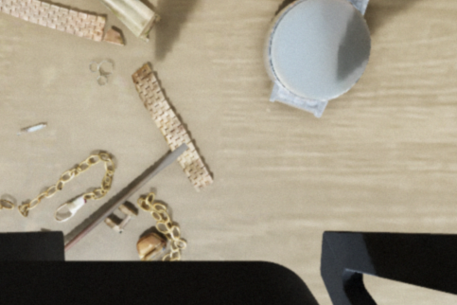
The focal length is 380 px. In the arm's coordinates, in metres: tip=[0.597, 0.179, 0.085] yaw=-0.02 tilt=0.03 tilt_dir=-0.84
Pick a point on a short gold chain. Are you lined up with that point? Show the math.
Short gold chain: pixel (147, 202)
Where the gripper would land: (182, 182)
Offset right in the image ≈ -0.019 m
Offset up in the image ≈ -0.008 m
Image right, in the arm's axes = (cos(yaw), sin(yaw)) = (cos(-0.02), sin(-0.02)) = (1.000, -0.020)
Image up, in the arm's axes = (-sin(yaw), cos(yaw)) = (0.020, 1.000)
Move = offset right × image right + offset up × image up = -0.019 × (1.000, -0.020) + (-0.008) × (0.020, 1.000) = (-0.019, -0.008) m
New position = tip + move = (0.597, 0.179) + (-0.019, -0.008) = (0.578, 0.171) m
Length of the move = √((-0.019)² + (-0.008)²) = 0.021 m
Lined up (within 0.02 m)? 0.021 ≥ 0.02, so no
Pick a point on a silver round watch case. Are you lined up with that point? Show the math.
Silver round watch case: pixel (334, 46)
Where the gripper would land: (182, 182)
Offset right in the image ≈ 0.067 m
Offset up in the image ≈ 0.066 m
Image right, in the arm's axes = (cos(yaw), sin(yaw)) = (cos(-0.02), sin(-0.02)) = (1.000, -0.020)
Image up, in the arm's axes = (-sin(yaw), cos(yaw)) = (0.020, 1.000)
Move = offset right × image right + offset up × image up = 0.067 × (1.000, -0.020) + 0.066 × (0.020, 1.000) = (0.068, 0.065) m
New position = tip + move = (0.597, 0.179) + (0.068, 0.065) = (0.665, 0.244) m
Length of the move = √(0.068² + 0.065²) = 0.094 m
Lined up (within 0.02 m)? 0.094 ≥ 0.02, so no
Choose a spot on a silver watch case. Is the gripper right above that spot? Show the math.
Silver watch case: pixel (316, 106)
Where the gripper would land: (182, 182)
Offset right in the image ≈ 0.062 m
Offset up in the image ≈ 0.039 m
Image right, in the arm's axes = (cos(yaw), sin(yaw)) = (cos(-0.02), sin(-0.02)) = (1.000, -0.020)
Image up, in the arm's axes = (-sin(yaw), cos(yaw)) = (0.020, 1.000)
Move = offset right × image right + offset up × image up = 0.062 × (1.000, -0.020) + 0.039 × (0.020, 1.000) = (0.063, 0.038) m
New position = tip + move = (0.597, 0.179) + (0.063, 0.038) = (0.660, 0.217) m
Length of the move = √(0.063² + 0.038²) = 0.074 m
Lined up (within 0.02 m)? 0.074 ≥ 0.02, so no
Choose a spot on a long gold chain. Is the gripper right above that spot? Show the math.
Long gold chain: pixel (72, 205)
Where the gripper would land: (182, 182)
Offset right in the image ≈ -0.056 m
Offset up in the image ≈ -0.010 m
Image right, in the arm's axes = (cos(yaw), sin(yaw)) = (cos(-0.02), sin(-0.02)) = (1.000, -0.020)
Image up, in the arm's axes = (-sin(yaw), cos(yaw)) = (0.020, 1.000)
Move = offset right × image right + offset up × image up = -0.056 × (1.000, -0.020) + (-0.010) × (0.020, 1.000) = (-0.056, -0.009) m
New position = tip + move = (0.597, 0.179) + (-0.056, -0.009) = (0.541, 0.170) m
Length of the move = √((-0.056)² + (-0.009)²) = 0.057 m
Lined up (within 0.02 m)? 0.057 ≥ 0.02, so no
